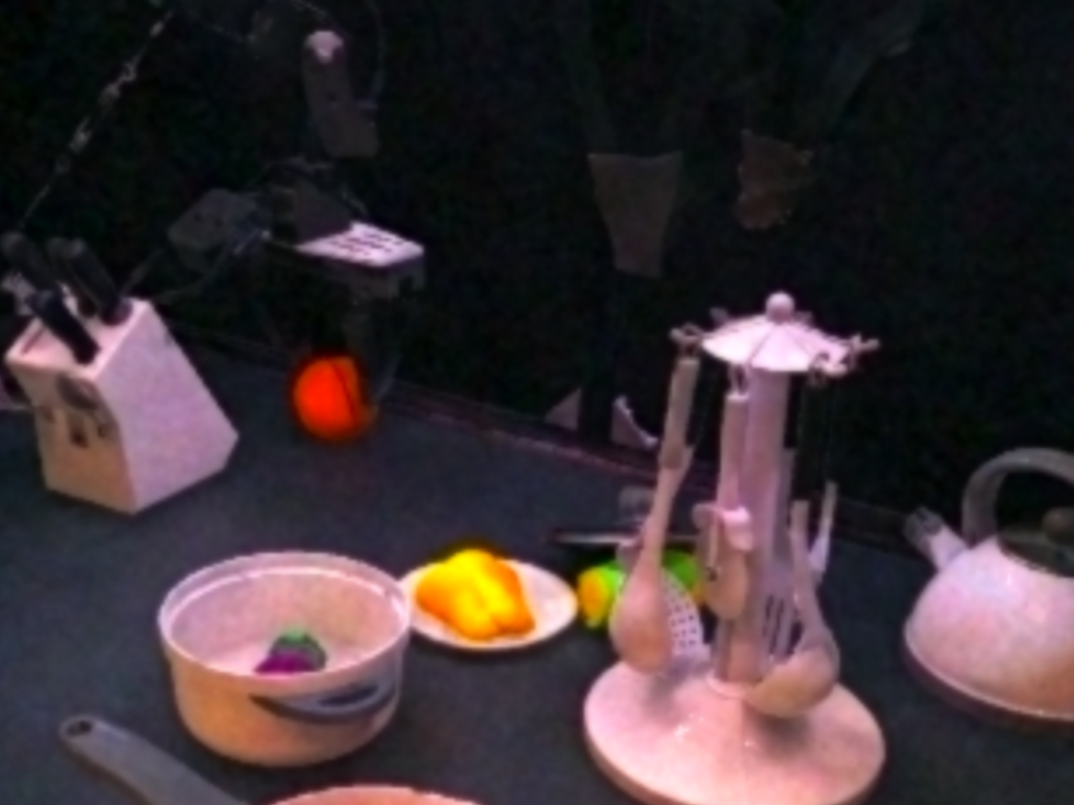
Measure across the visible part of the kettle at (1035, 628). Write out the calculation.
Physical span ≈ 13.9 cm
Edge pixels: (1029, 734), (1046, 448)
Span in pixels = √((1046 - 1029)² + (734 - 448)²) = 287 px
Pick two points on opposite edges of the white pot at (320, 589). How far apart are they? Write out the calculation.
Physical span ≈ 10.3 cm
Edge pixels: (167, 659), (402, 659)
Span in pixels = 402 - 167 = 235 px
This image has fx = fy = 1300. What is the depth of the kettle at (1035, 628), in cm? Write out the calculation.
Depth = focal length · physical span / span in pixels = 1300 · 13.9 / 287 = 63.0 cm
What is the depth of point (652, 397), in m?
0.873
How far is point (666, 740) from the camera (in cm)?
59.1
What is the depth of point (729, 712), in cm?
59.0
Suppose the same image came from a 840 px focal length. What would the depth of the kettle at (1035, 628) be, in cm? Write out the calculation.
Depth = focal length · physical span / span in pixels = 840 · 13.9 / 287 = 40.7 cm
